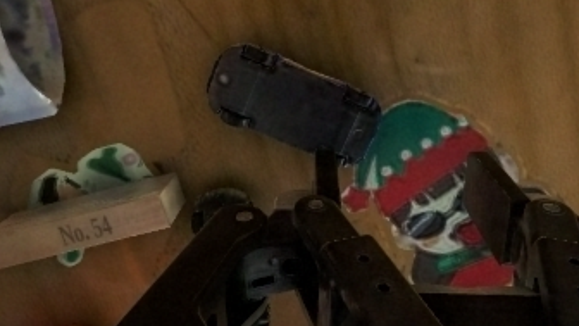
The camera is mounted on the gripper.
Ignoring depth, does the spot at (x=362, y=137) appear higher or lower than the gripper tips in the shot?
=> higher
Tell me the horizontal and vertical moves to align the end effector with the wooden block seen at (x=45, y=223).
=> left: 13.7 cm, then down: 2.5 cm
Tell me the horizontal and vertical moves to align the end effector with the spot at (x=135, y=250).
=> left: 11.3 cm, then down: 5.4 cm
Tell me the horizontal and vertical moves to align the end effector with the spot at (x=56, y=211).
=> left: 13.9 cm, then down: 2.7 cm
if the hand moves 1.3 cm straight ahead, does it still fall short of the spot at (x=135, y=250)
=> yes
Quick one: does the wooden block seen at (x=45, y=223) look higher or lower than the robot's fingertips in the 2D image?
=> lower
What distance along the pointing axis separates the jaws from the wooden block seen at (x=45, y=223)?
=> 0.7 cm
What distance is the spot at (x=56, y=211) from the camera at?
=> 19.5 cm
